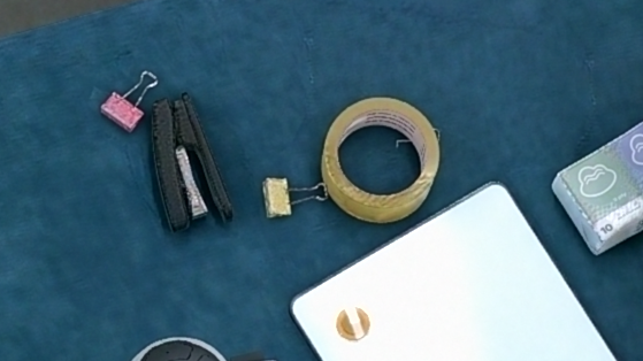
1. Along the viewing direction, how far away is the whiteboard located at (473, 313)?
Its depth is about 2.35 metres.
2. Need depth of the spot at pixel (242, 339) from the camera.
The depth is 2.33 metres.
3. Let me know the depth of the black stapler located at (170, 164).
Its depth is about 2.34 metres.
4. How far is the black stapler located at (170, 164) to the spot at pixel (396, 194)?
Around 0.20 metres, point to point.
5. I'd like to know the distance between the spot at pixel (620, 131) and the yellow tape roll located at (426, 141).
It comes to 0.19 metres.
